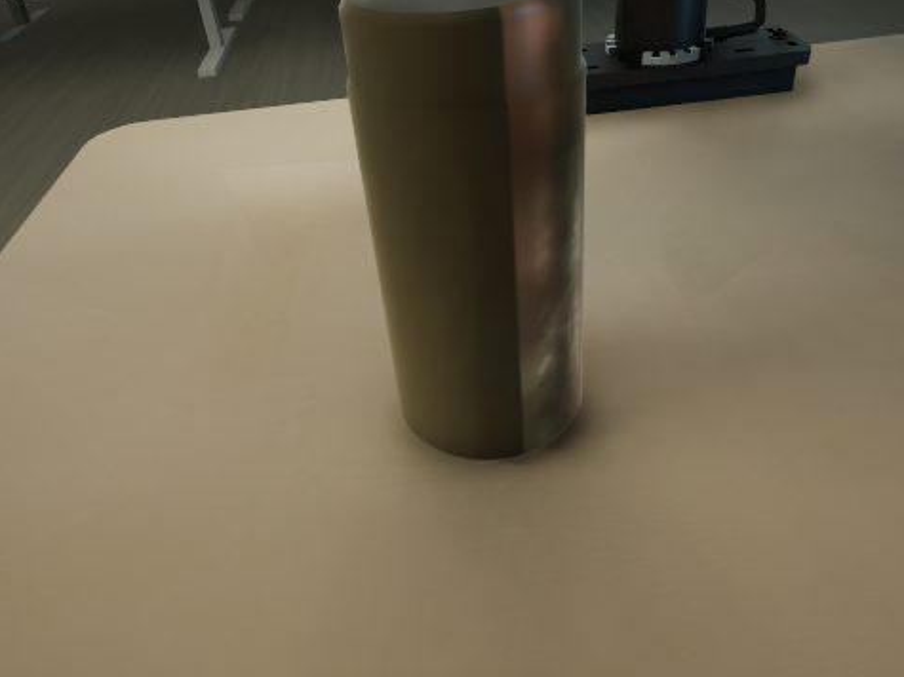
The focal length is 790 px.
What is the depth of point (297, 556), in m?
0.265
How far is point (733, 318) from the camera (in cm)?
35.0
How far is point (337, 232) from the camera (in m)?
0.447
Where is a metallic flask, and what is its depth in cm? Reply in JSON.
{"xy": [461, 297], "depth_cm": 24.8}
